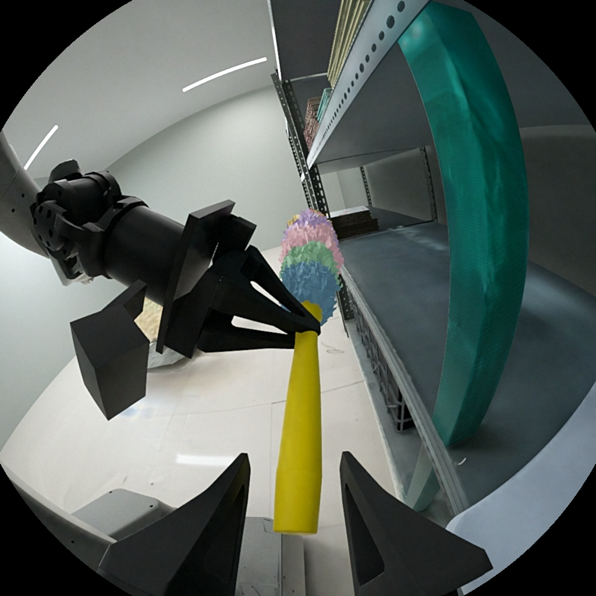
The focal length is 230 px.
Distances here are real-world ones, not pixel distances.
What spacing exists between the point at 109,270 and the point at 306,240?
22.2cm

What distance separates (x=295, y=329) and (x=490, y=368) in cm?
17.4

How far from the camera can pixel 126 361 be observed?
0.209 ft

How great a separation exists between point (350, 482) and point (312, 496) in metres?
0.01

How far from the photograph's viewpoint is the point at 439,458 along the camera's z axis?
0.20m

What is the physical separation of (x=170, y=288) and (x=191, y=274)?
2.1cm

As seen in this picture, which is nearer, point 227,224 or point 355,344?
point 227,224

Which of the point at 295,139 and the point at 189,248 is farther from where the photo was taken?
the point at 295,139

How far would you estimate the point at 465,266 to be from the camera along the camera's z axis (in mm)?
136

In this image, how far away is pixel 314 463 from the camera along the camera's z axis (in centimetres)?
7.6

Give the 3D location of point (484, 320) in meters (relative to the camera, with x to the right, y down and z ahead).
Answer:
(0.131, 0.016, 0.128)

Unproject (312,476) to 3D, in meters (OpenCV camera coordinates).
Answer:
(0.005, 0.067, 0.070)

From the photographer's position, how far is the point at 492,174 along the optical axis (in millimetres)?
87

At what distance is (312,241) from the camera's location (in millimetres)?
272

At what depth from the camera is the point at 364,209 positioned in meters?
1.11

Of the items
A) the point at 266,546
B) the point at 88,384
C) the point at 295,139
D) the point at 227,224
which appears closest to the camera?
the point at 88,384

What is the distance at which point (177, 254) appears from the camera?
10.8cm

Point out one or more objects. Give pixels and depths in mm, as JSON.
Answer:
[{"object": "multicoloured feather duster", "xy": [288, 508], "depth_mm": 58}]
